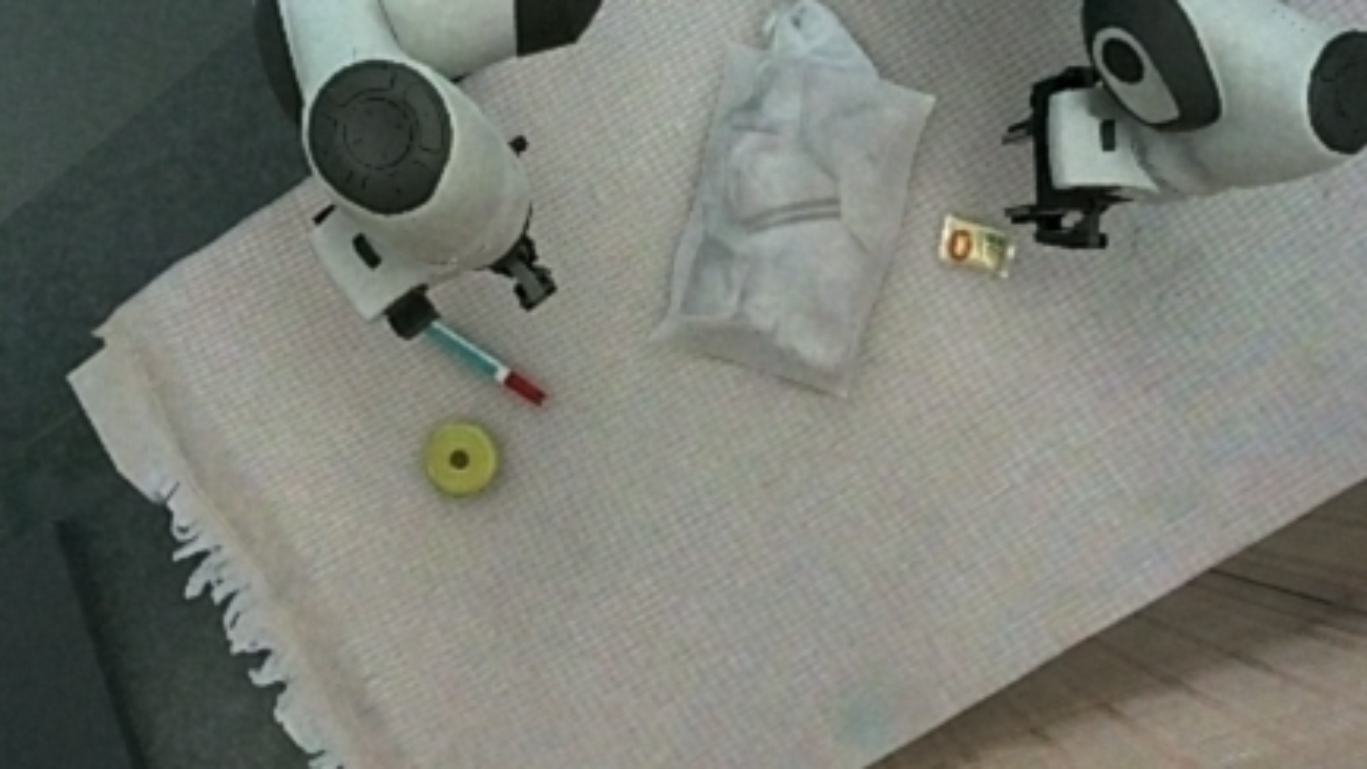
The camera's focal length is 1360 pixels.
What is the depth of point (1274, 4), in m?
0.778
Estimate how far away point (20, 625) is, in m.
2.023
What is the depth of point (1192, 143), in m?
0.846
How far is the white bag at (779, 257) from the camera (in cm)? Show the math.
Actual size: about 27.0 cm
Edge pixels: (750, 365), (832, 63)
Size in pixels = sqrt((832 - 750)^2 + (365 - 63)^2) = 313 px
Distance from the camera = focal length * actual size / size in pixels = 1360 * 27.0 / 313 = 117.3 cm
